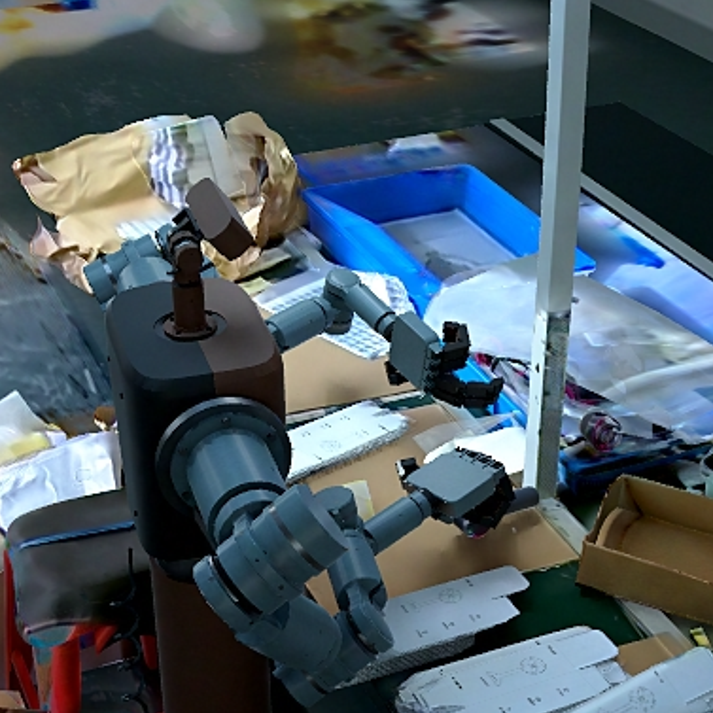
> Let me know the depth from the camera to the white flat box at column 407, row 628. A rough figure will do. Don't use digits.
seven feet
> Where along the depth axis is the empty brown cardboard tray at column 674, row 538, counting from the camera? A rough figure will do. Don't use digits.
eight feet
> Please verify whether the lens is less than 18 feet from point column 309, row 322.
yes
